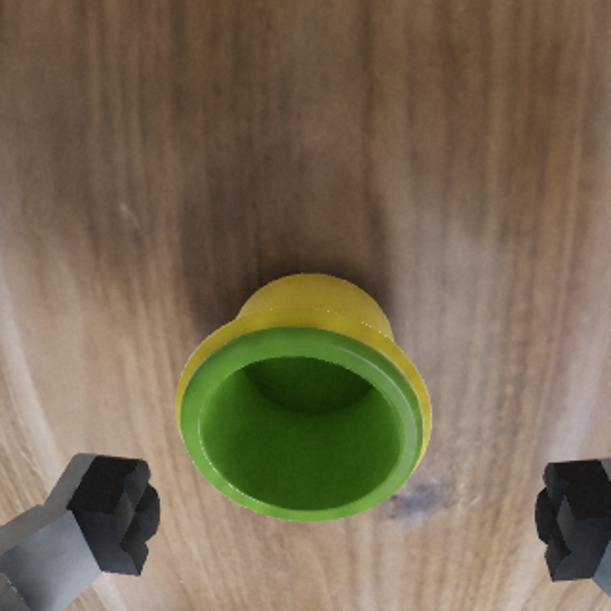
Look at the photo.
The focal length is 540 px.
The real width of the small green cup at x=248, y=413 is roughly 50 mm.
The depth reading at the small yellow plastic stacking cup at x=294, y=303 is 115 mm.
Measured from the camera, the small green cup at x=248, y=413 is 134 mm away.
